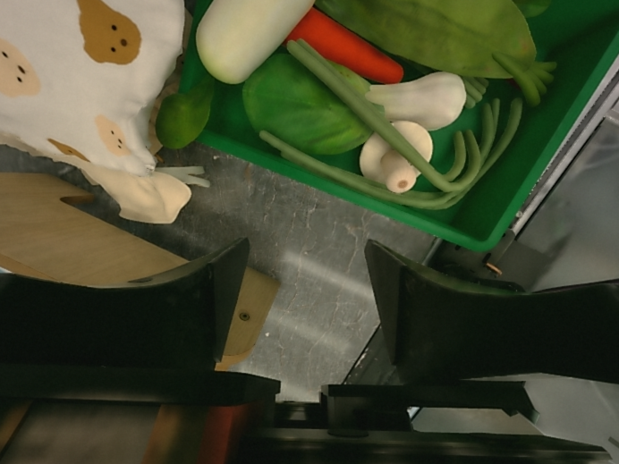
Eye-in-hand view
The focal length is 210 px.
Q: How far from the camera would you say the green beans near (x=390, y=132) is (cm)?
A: 19.9
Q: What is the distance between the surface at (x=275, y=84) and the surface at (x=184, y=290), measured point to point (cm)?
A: 21.2
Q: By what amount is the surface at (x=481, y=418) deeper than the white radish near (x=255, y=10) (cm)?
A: 19.4
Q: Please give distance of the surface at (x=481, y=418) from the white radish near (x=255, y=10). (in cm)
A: 61.6
